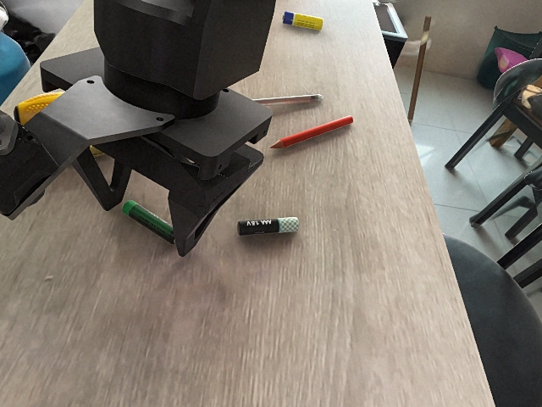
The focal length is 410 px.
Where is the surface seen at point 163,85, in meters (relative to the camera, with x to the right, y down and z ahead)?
(-0.047, -0.052, 0.178)

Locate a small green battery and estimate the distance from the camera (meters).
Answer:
(128, 208), 0.271 meters

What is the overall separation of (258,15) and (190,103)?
4.9 centimetres

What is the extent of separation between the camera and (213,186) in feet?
0.627

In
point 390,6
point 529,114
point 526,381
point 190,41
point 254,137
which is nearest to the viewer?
point 190,41

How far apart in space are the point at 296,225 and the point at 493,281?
1.794 ft

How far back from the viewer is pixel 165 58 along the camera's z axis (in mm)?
163

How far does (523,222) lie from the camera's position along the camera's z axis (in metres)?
1.728

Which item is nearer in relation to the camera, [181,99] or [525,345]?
[181,99]

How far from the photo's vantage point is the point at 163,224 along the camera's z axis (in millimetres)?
267

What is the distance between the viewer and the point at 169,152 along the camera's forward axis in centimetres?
19.1

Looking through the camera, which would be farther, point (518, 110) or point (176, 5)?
point (518, 110)

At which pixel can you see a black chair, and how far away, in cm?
(530, 118), 167.2 cm

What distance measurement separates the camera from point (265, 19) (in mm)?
186

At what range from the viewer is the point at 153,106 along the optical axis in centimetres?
18.4

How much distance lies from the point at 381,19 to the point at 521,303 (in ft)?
2.454

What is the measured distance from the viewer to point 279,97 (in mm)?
385

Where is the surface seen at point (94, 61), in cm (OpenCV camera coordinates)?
(-9.2, -7.4, 21.2)

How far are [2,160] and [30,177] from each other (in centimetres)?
1.4

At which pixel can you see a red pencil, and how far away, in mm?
(315, 131), 365 mm
